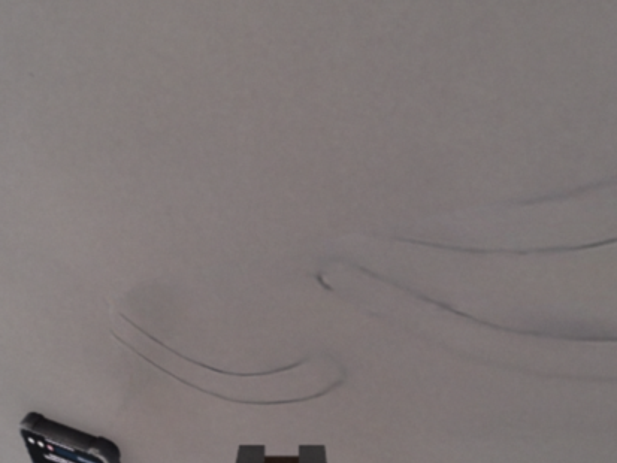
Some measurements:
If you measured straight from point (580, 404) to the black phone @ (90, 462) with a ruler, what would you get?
35.4 centimeters.
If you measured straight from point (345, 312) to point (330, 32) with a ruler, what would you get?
14.7 centimeters.
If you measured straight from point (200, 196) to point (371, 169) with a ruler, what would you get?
9.1 centimeters.
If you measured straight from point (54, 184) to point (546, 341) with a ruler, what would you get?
25.4 centimeters.
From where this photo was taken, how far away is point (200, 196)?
36.9 centimeters.
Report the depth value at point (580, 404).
35.7 centimeters.
